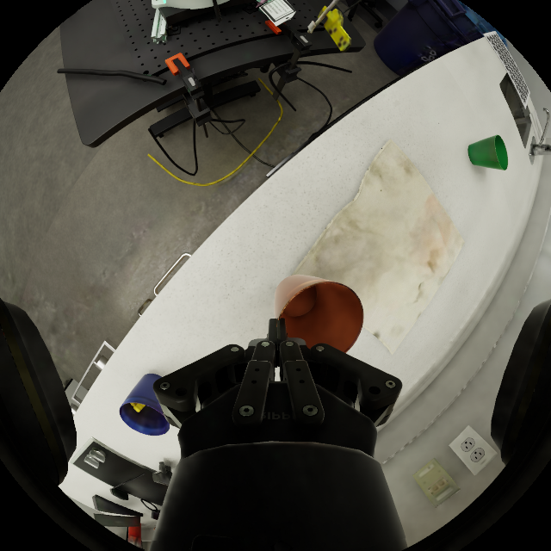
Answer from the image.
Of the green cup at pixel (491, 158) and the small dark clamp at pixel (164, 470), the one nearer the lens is the green cup.
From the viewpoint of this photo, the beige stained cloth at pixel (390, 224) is 32.6 cm away.
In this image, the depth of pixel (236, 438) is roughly 7.1 cm.
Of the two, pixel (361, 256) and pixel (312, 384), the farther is pixel (361, 256).
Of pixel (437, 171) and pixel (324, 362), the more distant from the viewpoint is pixel (437, 171).
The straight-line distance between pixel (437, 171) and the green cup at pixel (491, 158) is 14.9 cm.
